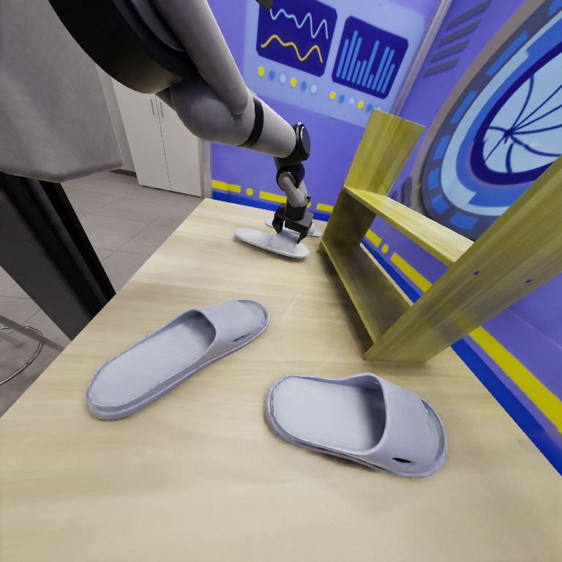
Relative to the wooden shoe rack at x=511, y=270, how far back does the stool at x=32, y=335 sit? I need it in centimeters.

49.8 cm

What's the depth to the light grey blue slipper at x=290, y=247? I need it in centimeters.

55.0 cm

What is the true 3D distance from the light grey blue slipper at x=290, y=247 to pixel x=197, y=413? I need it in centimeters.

44.3 cm

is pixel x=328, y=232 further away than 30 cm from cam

Yep

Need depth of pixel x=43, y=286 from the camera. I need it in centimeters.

40.8 cm

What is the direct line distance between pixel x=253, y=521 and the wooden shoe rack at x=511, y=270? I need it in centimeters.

41.0 cm

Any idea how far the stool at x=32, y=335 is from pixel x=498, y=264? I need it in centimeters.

138.3 cm

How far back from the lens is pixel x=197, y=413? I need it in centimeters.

23.8 cm

